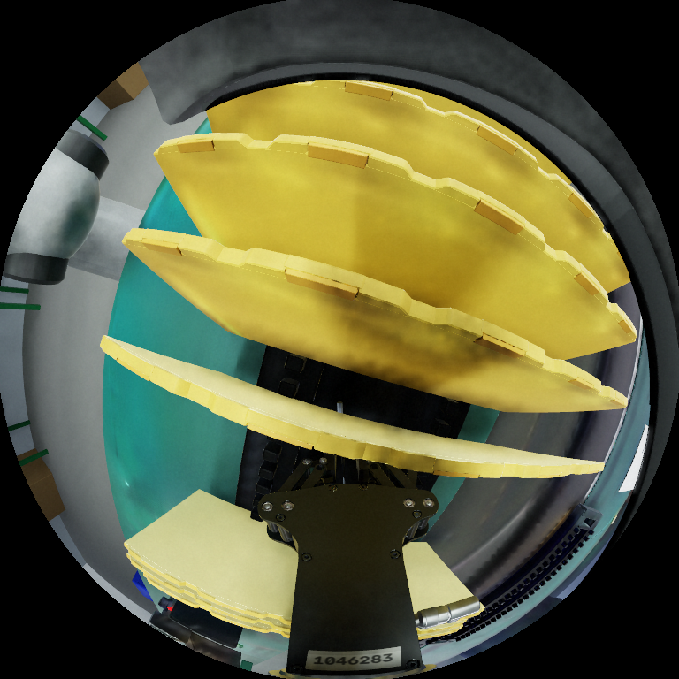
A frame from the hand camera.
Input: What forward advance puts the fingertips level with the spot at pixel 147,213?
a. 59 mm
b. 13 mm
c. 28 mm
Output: a.
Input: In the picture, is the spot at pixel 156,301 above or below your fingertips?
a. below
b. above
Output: b.
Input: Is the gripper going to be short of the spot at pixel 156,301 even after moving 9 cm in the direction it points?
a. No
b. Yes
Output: a.
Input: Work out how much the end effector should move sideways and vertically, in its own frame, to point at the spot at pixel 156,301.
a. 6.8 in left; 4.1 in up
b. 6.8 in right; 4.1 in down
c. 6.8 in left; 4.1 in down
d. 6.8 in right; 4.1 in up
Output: a.
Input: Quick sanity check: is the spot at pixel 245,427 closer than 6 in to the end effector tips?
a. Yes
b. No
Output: a.
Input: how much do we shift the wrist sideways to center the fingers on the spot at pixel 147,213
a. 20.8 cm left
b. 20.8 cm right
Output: a.
